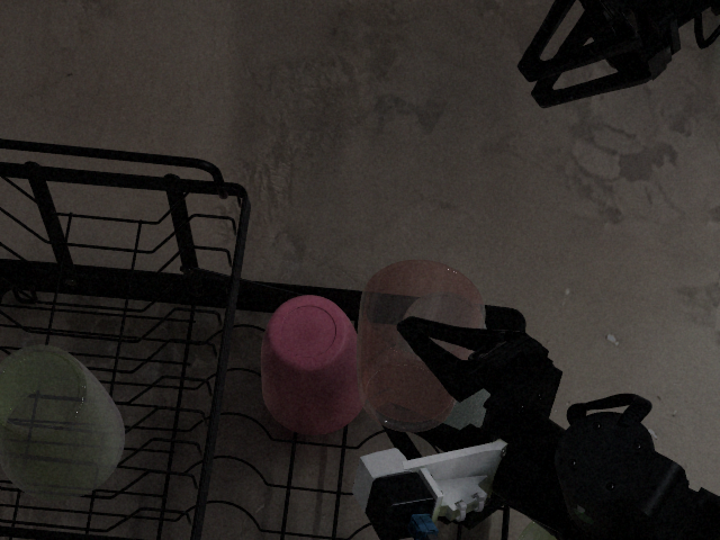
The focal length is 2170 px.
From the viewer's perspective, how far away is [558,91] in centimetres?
151.8

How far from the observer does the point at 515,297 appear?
1.669 m

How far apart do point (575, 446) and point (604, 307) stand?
44.0 cm

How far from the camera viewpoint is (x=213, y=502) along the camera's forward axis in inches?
62.18

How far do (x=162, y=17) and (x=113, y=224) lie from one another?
0.628 feet

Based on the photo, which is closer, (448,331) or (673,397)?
(448,331)

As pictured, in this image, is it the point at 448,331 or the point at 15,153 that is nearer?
the point at 448,331

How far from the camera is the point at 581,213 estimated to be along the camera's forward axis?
169.7cm

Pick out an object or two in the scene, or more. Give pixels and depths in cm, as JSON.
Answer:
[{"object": "black dish rack", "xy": [21, 272], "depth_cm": 163.6}, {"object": "green clear cup", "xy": [44, 437], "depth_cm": 131.9}, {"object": "opaque pink cup", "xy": [308, 330], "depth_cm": 152.4}]

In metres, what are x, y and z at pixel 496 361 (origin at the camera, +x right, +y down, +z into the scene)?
(0.083, 0.056, 1.318)

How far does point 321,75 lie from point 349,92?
1.10 inches

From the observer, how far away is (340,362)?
1.521 metres

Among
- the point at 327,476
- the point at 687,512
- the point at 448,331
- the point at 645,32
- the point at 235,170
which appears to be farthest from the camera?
the point at 235,170

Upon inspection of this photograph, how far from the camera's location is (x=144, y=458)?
1625mm

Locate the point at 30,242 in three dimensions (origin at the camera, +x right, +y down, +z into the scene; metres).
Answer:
(-0.259, -0.022, 1.703)

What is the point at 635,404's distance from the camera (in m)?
1.246

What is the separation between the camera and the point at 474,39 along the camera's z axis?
5.793ft

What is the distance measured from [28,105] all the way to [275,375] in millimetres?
367
